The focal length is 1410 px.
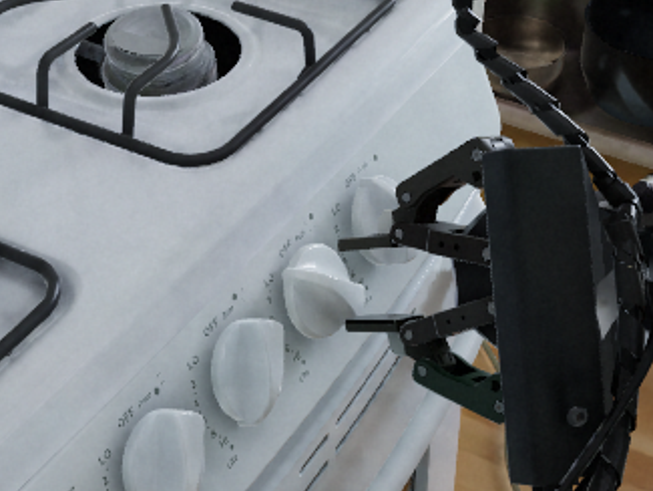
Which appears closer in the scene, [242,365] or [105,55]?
[242,365]

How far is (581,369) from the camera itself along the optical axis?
558 millimetres

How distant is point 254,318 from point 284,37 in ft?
0.78

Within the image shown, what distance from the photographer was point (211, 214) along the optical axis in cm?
70.8

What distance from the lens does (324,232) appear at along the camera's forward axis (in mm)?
772

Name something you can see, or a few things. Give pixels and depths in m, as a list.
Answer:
- knob (167, 441): 0.644 m
- black stove grate (284, 99): 0.787 m

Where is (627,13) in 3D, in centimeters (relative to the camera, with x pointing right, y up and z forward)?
(53.2, 41.0, 247.3)

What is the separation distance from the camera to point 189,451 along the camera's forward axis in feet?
2.11

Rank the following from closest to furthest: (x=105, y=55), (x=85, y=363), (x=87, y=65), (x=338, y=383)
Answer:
(x=85, y=363), (x=338, y=383), (x=105, y=55), (x=87, y=65)

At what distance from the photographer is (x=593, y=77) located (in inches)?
92.64

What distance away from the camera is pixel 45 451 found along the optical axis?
24.05 inches

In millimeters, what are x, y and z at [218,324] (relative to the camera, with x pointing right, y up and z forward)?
(-54, -40, 701)

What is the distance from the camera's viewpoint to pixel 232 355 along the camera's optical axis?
689 mm

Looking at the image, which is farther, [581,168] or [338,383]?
[338,383]

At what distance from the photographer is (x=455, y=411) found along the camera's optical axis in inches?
43.06

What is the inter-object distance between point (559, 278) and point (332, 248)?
242 millimetres

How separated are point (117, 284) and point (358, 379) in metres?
0.21

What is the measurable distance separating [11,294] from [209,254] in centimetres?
9.8
